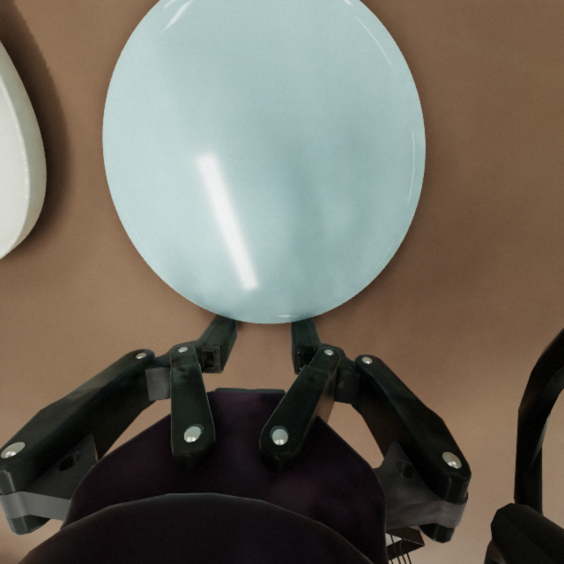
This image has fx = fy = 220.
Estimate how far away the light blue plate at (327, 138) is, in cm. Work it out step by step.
Physical size ≈ 16.0 cm
Opposite edges: (103, 161), (424, 161)
Size in the image = 424 − 103 = 321 px
Depth = focal length × physical size ÷ size in the image = 220 × 16.0 ÷ 321 = 11.0 cm
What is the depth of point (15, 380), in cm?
20.5
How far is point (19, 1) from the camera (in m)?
0.10
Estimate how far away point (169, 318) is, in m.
0.18
